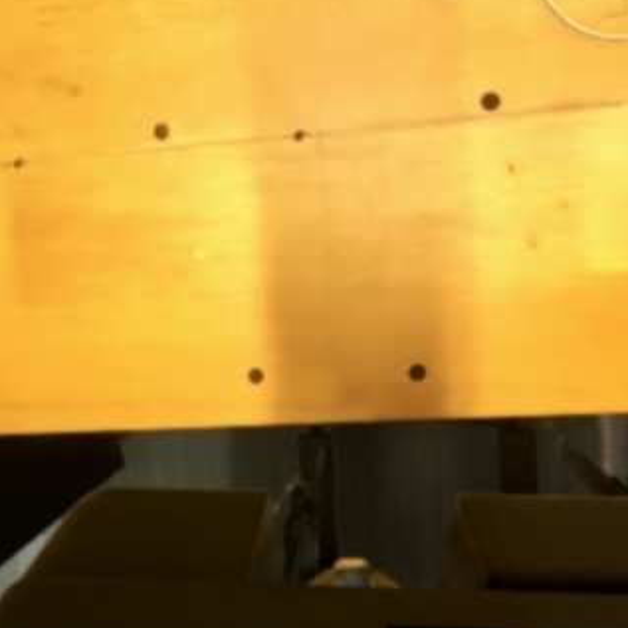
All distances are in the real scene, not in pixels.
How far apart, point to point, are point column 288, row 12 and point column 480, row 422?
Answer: 102.2 cm.
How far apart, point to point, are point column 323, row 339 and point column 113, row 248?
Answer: 11.8 cm.
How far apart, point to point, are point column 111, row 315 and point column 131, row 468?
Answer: 106.5 cm.
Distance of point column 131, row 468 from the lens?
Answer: 119.0 cm.
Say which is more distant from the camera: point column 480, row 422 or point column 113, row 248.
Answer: Point column 480, row 422.
